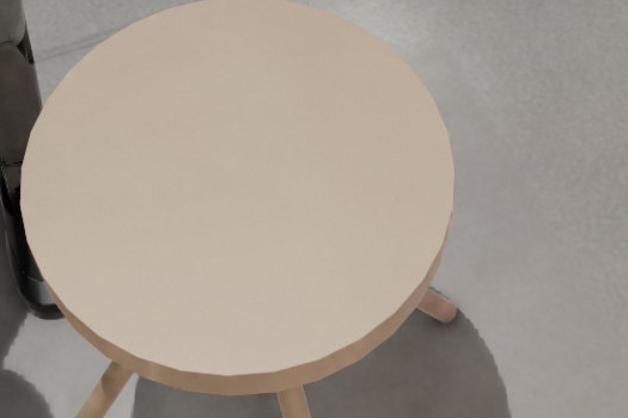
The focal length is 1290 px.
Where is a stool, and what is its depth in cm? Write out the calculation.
Pixel: (316, 171)
Endpoints: (20, 181), (398, 327)
Size in pixels = sqrt((398 - 20)^2 + (327 - 181)^2) = 405 px
True size: about 31.2 cm
Distance = focal length * true size / size in pixels = 1290 * 31.2 / 405 = 99.4 cm
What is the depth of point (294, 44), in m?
1.068
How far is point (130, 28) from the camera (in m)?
1.088
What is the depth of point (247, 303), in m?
0.939
